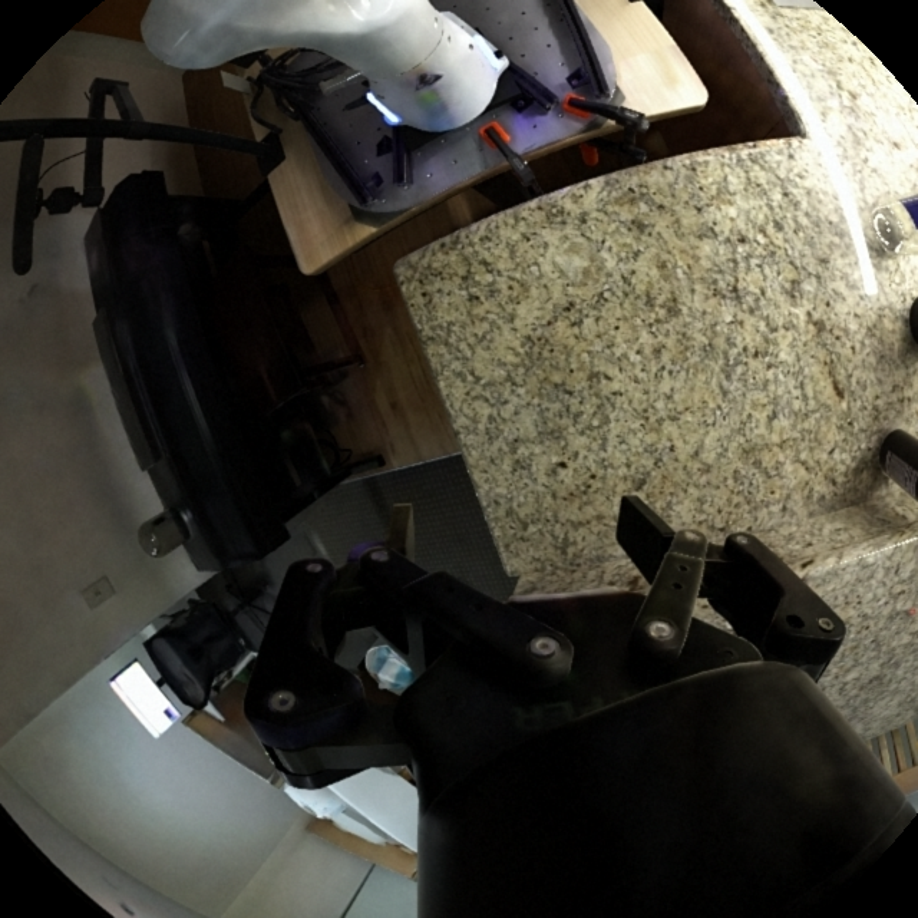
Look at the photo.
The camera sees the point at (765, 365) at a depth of 358 mm.
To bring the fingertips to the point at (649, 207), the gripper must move 199 mm right, 235 mm up and 247 mm forward.
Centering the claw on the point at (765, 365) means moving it 340 mm right and 69 mm up.
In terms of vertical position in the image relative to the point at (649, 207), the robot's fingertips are further down.
